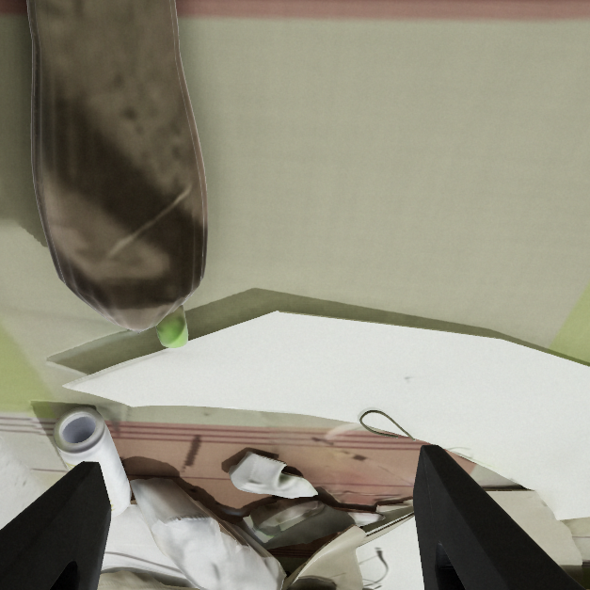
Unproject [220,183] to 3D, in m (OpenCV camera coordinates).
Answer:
(-0.018, -0.027, 0.126)

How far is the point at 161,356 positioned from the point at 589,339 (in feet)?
0.43

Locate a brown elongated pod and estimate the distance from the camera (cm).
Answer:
[137, 99], 9.2 cm

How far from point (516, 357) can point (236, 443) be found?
0.385ft

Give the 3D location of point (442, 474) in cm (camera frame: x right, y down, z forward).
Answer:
(2.2, 2.6, 7.8)

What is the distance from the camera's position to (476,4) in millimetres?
96

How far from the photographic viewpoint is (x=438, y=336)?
6.19 inches

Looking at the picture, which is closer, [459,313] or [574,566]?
[459,313]

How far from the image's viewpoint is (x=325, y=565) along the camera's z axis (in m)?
0.29

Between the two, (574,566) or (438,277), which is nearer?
(438,277)

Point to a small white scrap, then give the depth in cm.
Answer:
(252, 470), 22.5 cm

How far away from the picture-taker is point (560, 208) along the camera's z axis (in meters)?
0.13

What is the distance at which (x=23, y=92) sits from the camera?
0.367 ft

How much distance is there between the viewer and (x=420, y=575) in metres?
0.30

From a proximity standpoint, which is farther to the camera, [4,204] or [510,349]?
[510,349]

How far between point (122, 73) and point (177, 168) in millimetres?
19

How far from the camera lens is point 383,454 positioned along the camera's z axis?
22.3cm

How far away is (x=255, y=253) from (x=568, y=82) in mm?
81

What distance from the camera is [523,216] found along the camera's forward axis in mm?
130
